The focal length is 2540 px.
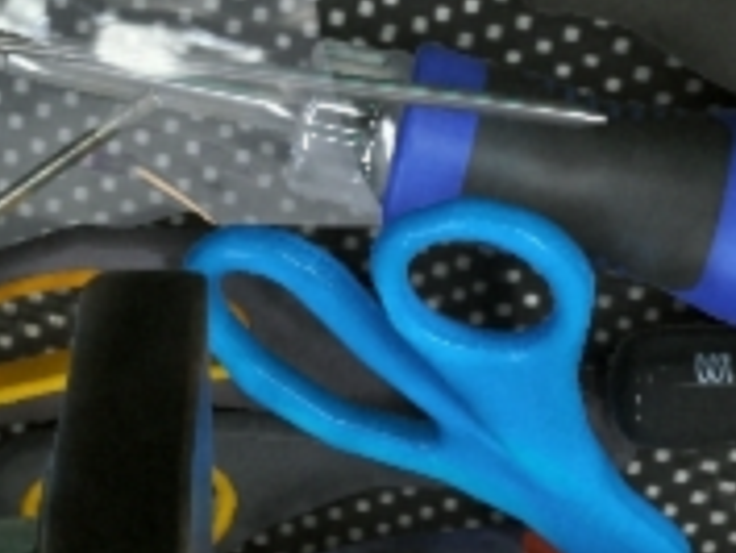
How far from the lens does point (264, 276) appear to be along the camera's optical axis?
1.498ft

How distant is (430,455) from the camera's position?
0.465m

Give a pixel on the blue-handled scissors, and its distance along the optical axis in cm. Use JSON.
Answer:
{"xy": [496, 401], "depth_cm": 45.0}

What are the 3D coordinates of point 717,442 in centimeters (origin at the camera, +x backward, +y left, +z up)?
(-45.9, -6.3, -3.0)

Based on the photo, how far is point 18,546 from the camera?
12.7cm

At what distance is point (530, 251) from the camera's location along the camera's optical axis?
1.378 ft

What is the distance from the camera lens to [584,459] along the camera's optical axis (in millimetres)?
459

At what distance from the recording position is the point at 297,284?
438mm

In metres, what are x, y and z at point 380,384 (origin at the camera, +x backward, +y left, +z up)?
(-0.468, -0.002, -0.020)

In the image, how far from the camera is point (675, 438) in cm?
45.7

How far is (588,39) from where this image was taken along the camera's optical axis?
444 millimetres
